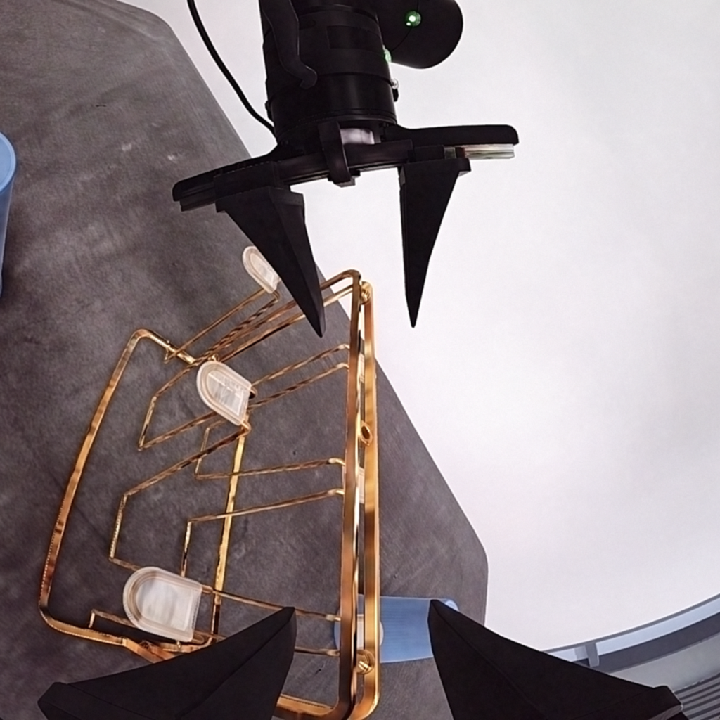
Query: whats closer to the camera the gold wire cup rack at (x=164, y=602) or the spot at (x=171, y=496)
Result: The gold wire cup rack at (x=164, y=602)
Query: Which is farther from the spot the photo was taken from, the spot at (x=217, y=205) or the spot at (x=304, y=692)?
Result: The spot at (x=304, y=692)
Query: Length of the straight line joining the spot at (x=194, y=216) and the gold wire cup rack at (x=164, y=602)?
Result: About 38.4 cm
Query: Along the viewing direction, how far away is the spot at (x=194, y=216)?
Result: About 35.6 cm
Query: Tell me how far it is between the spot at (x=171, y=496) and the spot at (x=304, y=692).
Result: About 21.4 cm
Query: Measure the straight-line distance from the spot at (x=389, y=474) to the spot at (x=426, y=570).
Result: About 16.9 cm
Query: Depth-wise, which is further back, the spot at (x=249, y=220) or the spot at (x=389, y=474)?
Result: The spot at (x=389, y=474)
